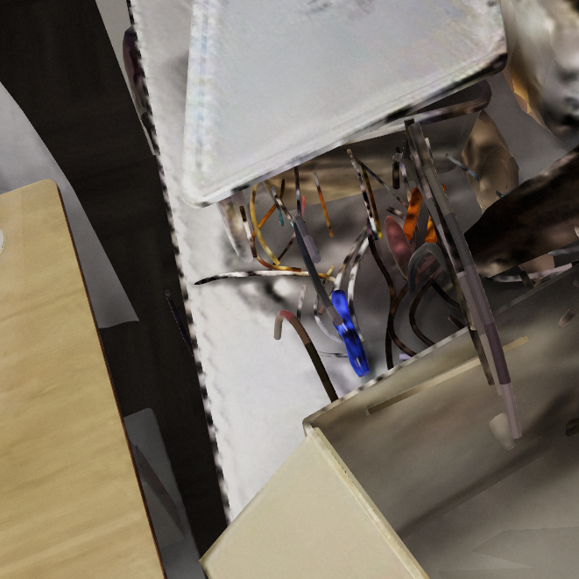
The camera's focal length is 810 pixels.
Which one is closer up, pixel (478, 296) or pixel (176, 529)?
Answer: Pixel (478, 296).
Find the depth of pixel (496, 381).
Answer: 0.49 metres.
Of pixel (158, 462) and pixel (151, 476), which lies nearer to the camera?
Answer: Pixel (151, 476).
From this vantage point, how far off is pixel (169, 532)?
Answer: 1.62 metres.
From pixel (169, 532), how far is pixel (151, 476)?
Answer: 0.18 metres.
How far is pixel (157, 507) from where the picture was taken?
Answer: 1.52 metres.
